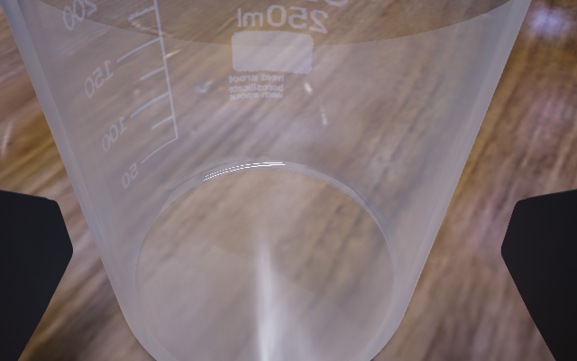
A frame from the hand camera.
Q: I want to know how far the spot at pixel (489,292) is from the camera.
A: 0.123 meters
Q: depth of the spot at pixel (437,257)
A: 0.129 meters
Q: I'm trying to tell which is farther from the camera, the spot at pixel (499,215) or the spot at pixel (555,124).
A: The spot at pixel (555,124)
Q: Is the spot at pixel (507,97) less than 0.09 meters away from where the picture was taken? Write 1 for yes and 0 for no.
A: 0
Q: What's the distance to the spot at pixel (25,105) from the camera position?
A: 0.165 meters
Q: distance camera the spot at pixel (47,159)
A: 0.148 meters
